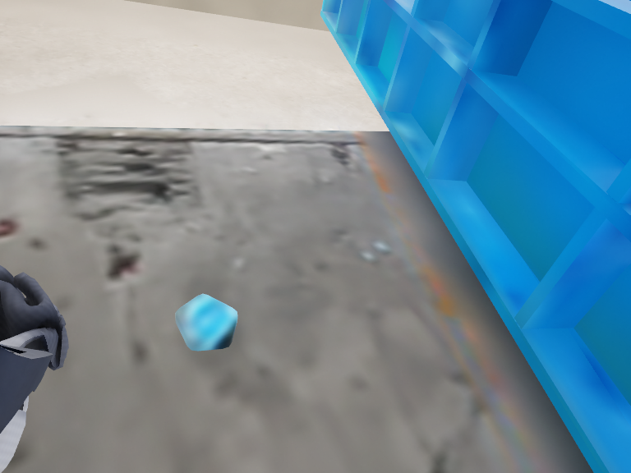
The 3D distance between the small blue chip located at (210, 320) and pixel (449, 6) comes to 14.5 centimeters.
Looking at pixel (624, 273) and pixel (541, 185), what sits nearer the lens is pixel (624, 273).
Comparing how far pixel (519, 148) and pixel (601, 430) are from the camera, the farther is pixel (519, 148).
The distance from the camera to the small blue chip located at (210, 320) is 12.3 centimeters.
